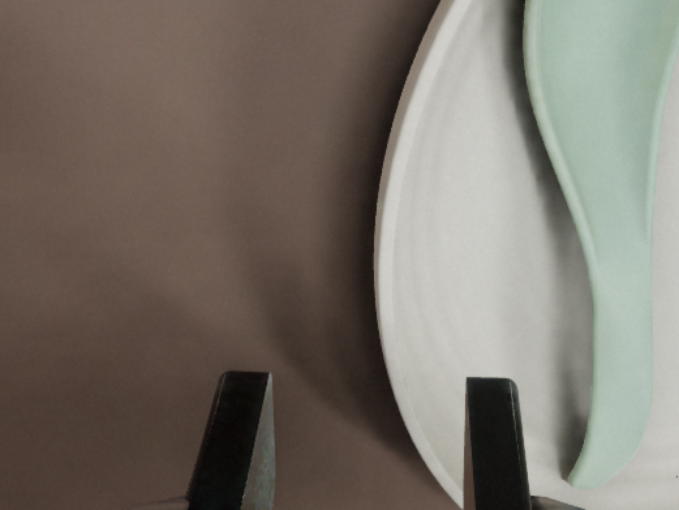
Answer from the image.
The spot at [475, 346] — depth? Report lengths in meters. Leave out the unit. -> 0.255
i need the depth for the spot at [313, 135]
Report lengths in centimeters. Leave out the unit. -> 22.8
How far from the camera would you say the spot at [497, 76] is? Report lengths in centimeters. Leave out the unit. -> 22.8
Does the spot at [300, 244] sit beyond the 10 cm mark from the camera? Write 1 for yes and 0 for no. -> 1
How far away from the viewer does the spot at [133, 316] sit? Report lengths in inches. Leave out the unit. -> 9.1
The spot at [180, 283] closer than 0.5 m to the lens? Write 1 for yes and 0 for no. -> 1
